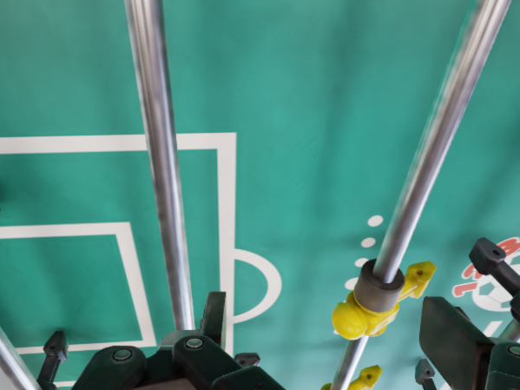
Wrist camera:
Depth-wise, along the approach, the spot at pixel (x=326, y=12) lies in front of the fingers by 4.3 inches.
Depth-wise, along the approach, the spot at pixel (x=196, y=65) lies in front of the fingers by 4.7 inches.
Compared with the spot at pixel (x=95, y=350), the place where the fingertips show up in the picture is higher.
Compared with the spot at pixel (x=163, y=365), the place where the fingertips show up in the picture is higher.
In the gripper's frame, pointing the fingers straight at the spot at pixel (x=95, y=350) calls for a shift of 8.2 inches left and 7.5 inches down.
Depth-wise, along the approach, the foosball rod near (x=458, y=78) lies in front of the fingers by 1.8 inches.
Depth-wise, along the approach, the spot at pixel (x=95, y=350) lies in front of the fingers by 11.1 inches.
